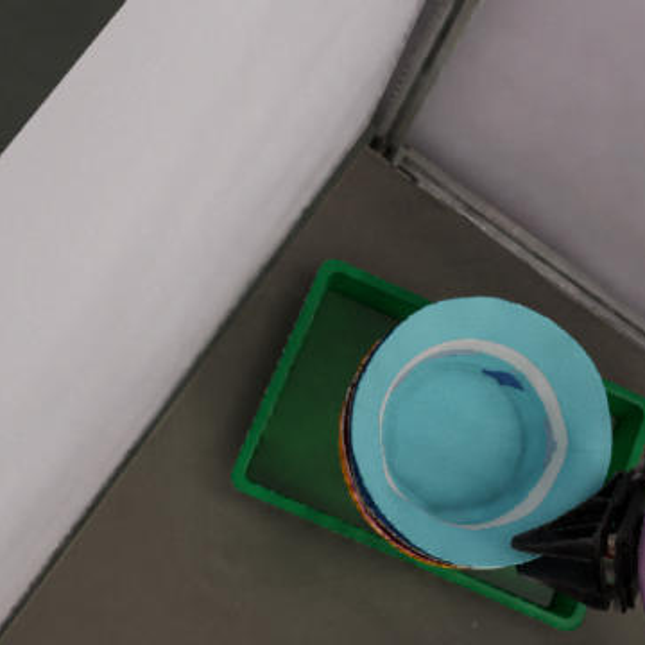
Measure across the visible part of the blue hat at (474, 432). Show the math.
Real size ~ 23.6 cm
Endpoints: (392, 524), (566, 332)
Size in the image = sqrt((566 - 392)**2 + (524 - 332)**2) = 259 px
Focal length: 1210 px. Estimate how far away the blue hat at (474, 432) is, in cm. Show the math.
Depth = focal length * real size / size in the image = 1210 * 23.6 / 259 = 110.3 cm
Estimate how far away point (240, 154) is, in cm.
68.5
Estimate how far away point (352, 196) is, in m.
1.299
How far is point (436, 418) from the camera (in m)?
1.185
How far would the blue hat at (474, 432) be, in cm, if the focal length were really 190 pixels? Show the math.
Depth = focal length * real size / size in the image = 190 * 23.6 / 259 = 17.3 cm
